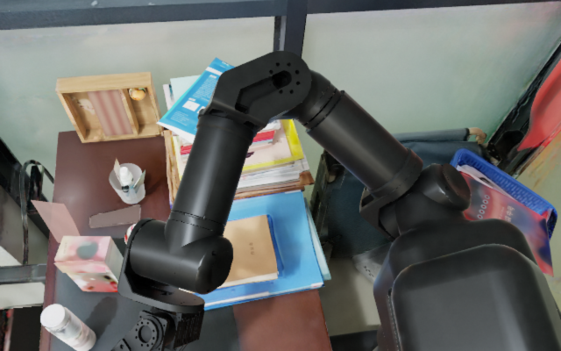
Operator: Is the flat grey-brown slab at (x=124, y=218) farther from the camera than the surface at (x=510, y=195), or is it the other way around?
Robot: the surface at (x=510, y=195)
Operator: Compared with the light blue book at (x=184, y=83), is the pink box at (x=99, y=252) farther from the camera?
Robot: no
Operator: Roughly how much farther back than the surface at (x=65, y=330) is the surface at (x=34, y=342)?
Robot: 43.0 cm
